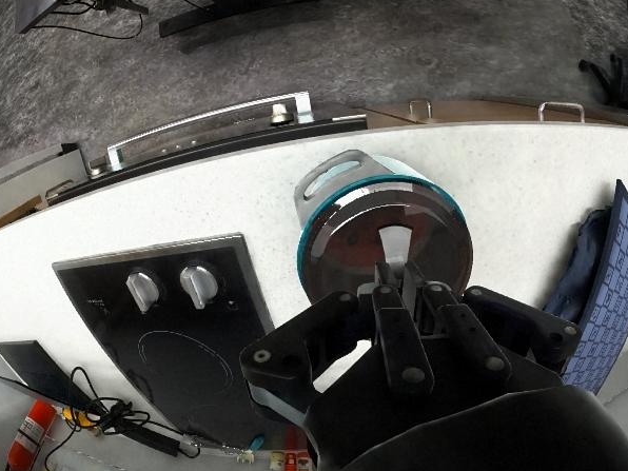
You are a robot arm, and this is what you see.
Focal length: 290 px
[INFO] distance from the dark blue cloth near (580,263) to the blue checkered panel near (619,240): 7.2 cm
[INFO] the blue checkered panel near (619,240) z-depth: 21.1 cm
[INFO] direct distance the surface at (448,158)–the surface at (290,149): 13.5 cm
[INFO] camera-to-surface at (84,430) distance: 54.7 cm
[INFO] camera-to-dark blue cloth near (580,263) distance: 23.4 cm
[INFO] the surface at (448,158) or the surface at (53,149) farther away: The surface at (53,149)
[INFO] the surface at (200,364) depth value: 34.3 cm
[INFO] greater camera distance (the surface at (313,325), the surface at (290,149)): The surface at (290,149)
